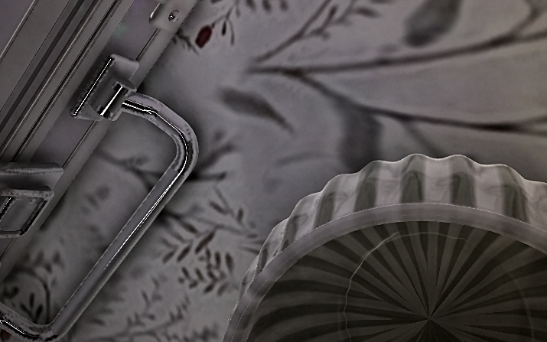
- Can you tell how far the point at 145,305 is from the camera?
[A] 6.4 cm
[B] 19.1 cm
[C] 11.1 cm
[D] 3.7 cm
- [B] 19.1 cm
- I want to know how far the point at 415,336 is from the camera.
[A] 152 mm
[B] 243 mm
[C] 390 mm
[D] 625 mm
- [A] 152 mm
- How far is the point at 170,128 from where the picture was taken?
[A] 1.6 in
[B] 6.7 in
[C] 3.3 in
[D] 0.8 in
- [B] 6.7 in
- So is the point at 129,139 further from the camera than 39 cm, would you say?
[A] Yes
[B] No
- [B] No
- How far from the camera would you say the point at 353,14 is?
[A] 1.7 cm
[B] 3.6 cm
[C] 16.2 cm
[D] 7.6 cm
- [C] 16.2 cm
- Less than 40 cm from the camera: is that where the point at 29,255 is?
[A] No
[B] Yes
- [B] Yes
